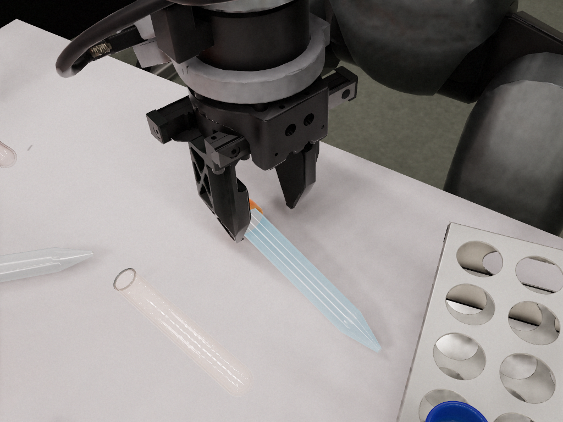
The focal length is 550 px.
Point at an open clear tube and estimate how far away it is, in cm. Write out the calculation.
Pixel: (158, 310)
Edge pixels: (174, 343), (194, 321)
Span in the image = √((194 - 174)² + (343 - 321)²) = 30 px
Real span ≈ 1.5 cm
Depth = focal length × real span / span in the image = 550 × 1.5 / 30 = 27.5 cm
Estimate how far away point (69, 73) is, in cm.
23.2
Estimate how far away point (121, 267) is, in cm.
32.5
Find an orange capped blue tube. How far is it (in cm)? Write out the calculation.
Pixel: (348, 320)
Edge pixels: (302, 293), (322, 273)
Span in the image = √((322 - 302)² + (293 - 273)²) = 28 px
Real span ≈ 1.5 cm
Depth = focal length × real span / span in the image = 550 × 1.5 / 28 = 29.5 cm
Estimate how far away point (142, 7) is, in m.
0.18
